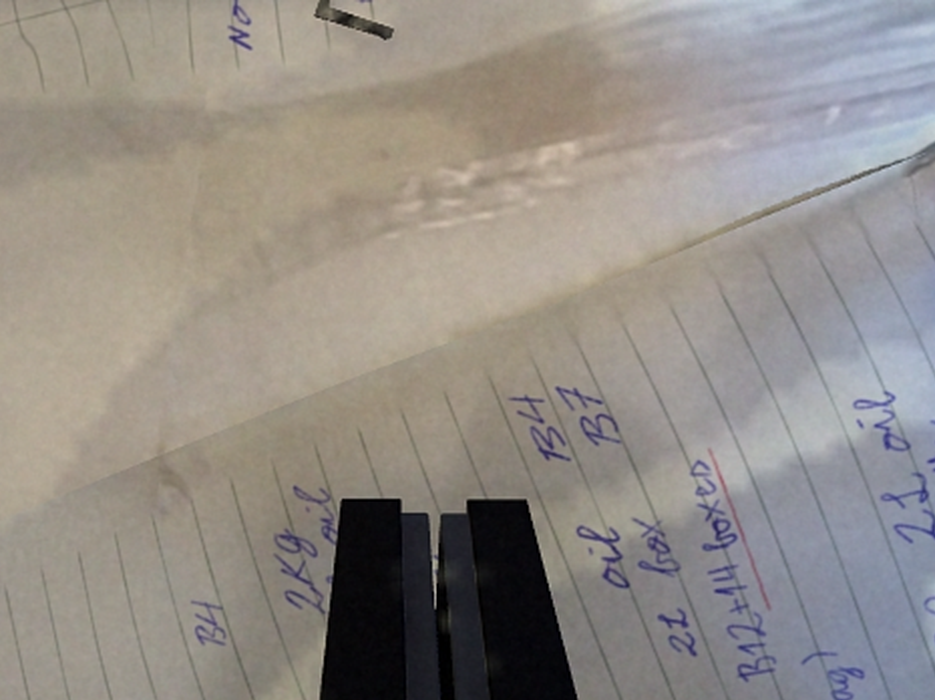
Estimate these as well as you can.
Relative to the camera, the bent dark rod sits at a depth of 14 centimetres.
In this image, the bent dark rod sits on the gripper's left.
